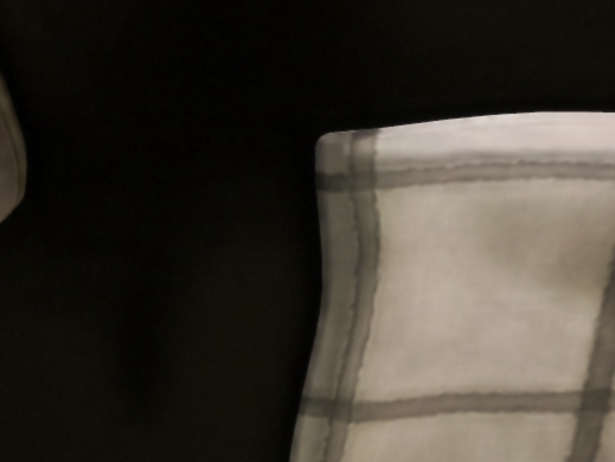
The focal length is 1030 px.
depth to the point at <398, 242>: 14 cm
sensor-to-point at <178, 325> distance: 15 cm
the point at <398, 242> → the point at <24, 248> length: 5 cm
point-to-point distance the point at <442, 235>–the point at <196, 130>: 3 cm
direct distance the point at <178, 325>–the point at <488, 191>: 5 cm
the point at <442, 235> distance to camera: 14 cm
